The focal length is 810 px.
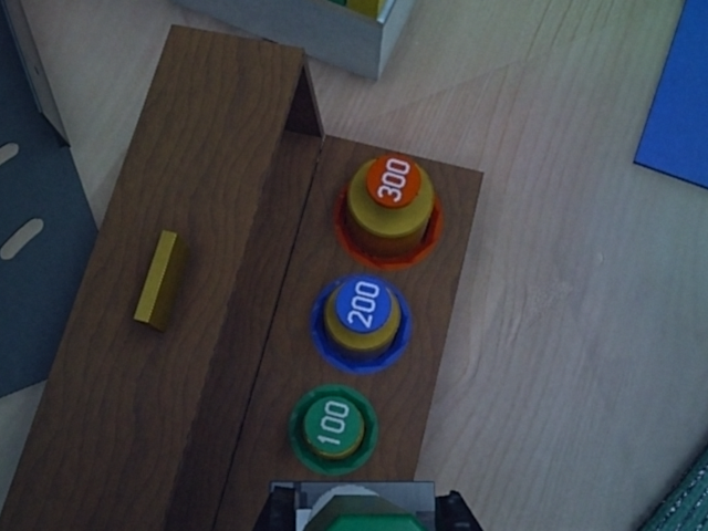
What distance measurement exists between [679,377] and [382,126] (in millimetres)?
177

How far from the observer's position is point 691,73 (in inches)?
15.66

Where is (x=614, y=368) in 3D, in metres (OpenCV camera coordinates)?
(0.115, 0.046, 0.364)

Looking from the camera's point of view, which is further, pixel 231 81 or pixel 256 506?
pixel 256 506

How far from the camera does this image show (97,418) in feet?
0.854

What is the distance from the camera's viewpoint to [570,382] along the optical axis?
36.2cm

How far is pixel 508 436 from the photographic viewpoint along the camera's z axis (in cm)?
35.6

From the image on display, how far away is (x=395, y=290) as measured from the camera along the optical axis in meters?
0.344

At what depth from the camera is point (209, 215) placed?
27.7cm

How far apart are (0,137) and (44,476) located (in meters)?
0.194

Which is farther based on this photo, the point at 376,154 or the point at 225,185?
the point at 376,154

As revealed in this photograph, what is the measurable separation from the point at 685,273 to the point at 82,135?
29.0 centimetres

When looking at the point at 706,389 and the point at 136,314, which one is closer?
the point at 136,314

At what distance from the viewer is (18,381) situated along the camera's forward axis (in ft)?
1.166

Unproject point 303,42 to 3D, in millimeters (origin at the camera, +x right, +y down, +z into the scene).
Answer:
(-24, -107, 388)

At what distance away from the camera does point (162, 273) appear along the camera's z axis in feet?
0.832

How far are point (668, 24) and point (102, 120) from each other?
0.927 feet
